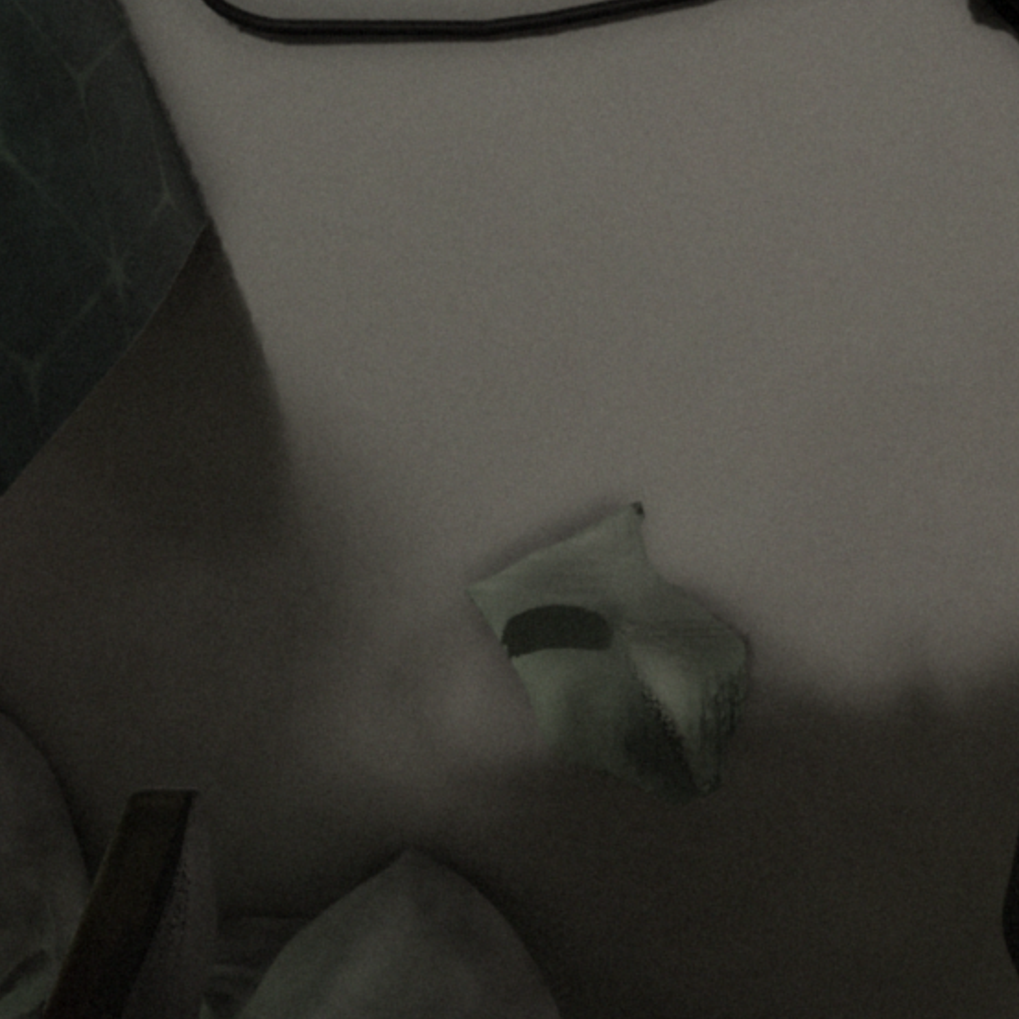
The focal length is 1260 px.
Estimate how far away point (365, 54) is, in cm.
31.1
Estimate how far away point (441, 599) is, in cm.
40.1
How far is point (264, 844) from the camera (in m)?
0.469
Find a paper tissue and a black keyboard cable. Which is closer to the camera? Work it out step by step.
Paper tissue: at (605, 658), depth ≈ 39.9 cm
Black keyboard cable: at (415, 26), depth ≈ 30.2 cm
Compare the depths: 30.2 < 39.9
Answer: black keyboard cable
